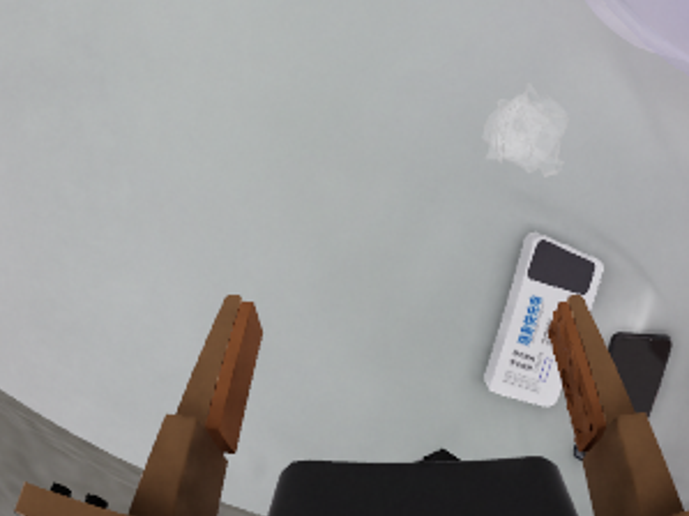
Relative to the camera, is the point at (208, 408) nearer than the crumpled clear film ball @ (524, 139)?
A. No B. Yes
B
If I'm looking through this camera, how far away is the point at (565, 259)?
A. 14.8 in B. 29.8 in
A
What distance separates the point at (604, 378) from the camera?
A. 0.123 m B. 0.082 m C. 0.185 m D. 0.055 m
B
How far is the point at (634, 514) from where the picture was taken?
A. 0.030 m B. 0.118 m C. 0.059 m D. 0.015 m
C
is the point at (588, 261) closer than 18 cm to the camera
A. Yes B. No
B
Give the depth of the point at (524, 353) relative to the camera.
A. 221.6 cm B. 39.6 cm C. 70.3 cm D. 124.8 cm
B
